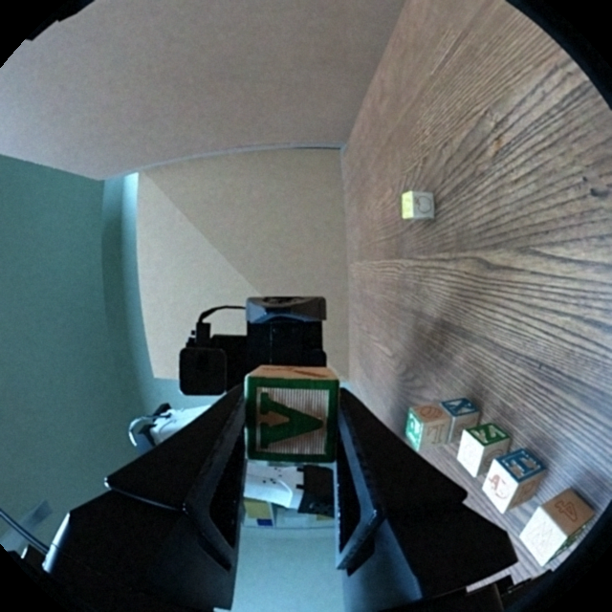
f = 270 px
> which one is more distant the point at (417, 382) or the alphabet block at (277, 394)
The farther one is the point at (417, 382).
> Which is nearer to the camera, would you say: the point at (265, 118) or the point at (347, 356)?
The point at (265, 118), I think.
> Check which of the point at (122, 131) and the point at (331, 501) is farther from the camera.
The point at (122, 131) is deeper.
